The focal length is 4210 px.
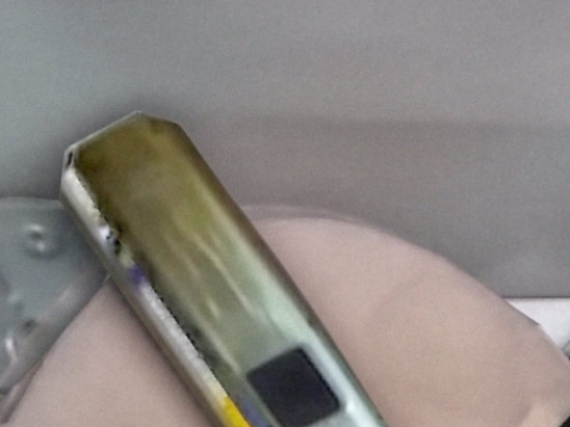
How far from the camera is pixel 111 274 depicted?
790mm

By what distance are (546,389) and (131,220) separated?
84 millimetres

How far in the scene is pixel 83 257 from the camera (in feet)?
2.688

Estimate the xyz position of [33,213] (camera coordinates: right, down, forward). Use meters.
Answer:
(-0.049, 0.000, 0.824)

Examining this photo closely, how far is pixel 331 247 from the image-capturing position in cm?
80.0

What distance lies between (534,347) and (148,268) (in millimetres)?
76

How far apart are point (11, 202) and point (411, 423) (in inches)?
3.80

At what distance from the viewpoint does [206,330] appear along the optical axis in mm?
774

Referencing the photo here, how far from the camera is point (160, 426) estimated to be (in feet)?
2.561

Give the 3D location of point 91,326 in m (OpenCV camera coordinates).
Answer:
(-0.037, 0.021, 0.793)

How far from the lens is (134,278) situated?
2.558 ft

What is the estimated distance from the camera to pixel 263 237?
801 mm

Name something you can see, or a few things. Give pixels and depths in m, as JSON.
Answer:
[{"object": "green vape pen", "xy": [287, 388], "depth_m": 0.769}]

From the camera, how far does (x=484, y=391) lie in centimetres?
79.1

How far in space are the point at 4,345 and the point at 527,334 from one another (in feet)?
0.330
